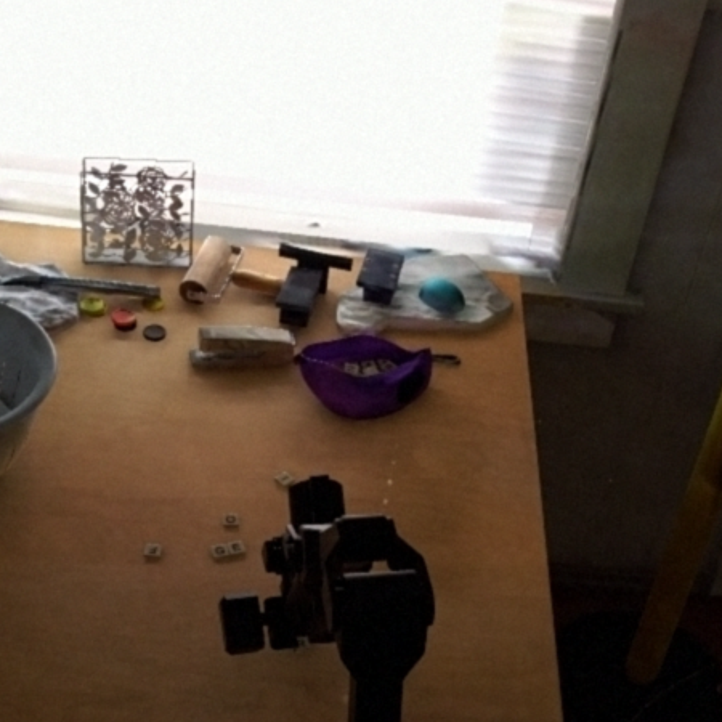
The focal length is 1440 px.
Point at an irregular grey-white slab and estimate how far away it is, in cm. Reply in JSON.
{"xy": [413, 313], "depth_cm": 207.3}
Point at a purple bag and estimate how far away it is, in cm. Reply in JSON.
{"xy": [360, 395], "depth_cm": 191.7}
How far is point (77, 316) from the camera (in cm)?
197.4
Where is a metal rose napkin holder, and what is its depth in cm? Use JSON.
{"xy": [174, 259], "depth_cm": 208.3}
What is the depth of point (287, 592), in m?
1.53
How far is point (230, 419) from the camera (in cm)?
188.6
